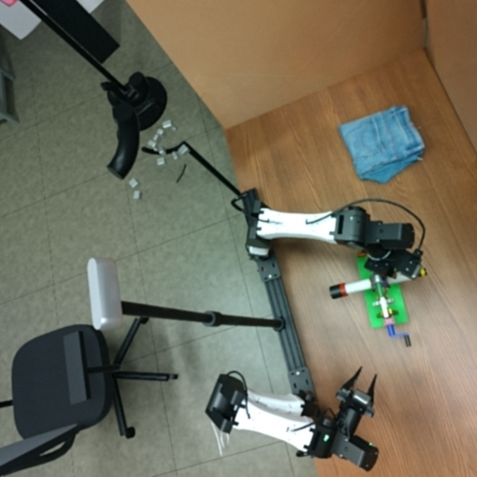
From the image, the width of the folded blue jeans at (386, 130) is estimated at 0.23 m.
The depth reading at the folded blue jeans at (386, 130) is 1.35 m.
